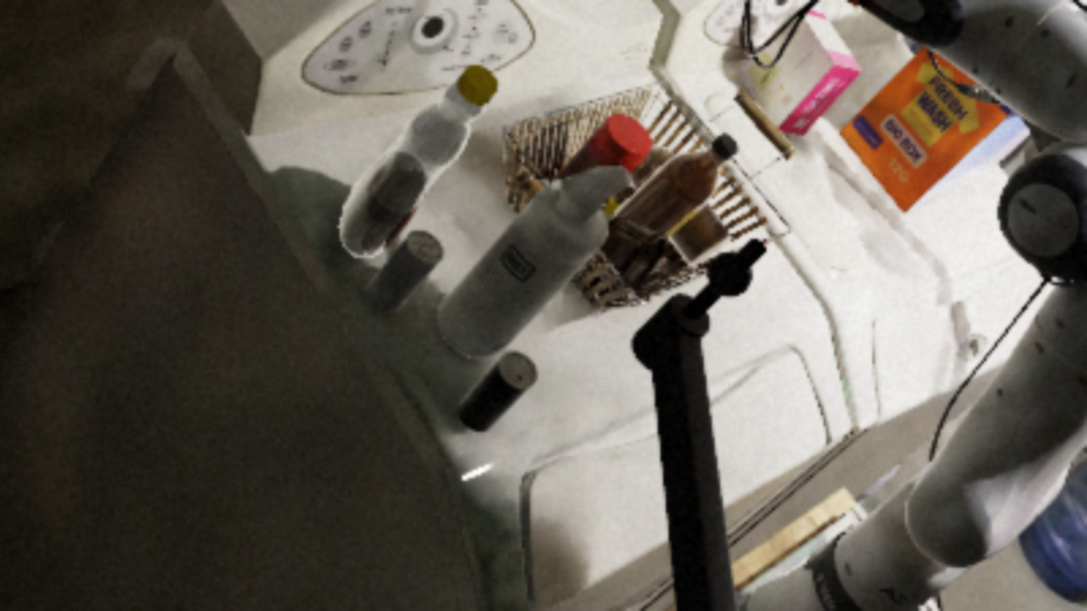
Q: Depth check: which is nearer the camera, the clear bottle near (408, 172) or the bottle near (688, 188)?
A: clear bottle
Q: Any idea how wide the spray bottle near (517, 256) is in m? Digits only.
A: 0.08
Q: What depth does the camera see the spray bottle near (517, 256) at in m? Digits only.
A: 1.53
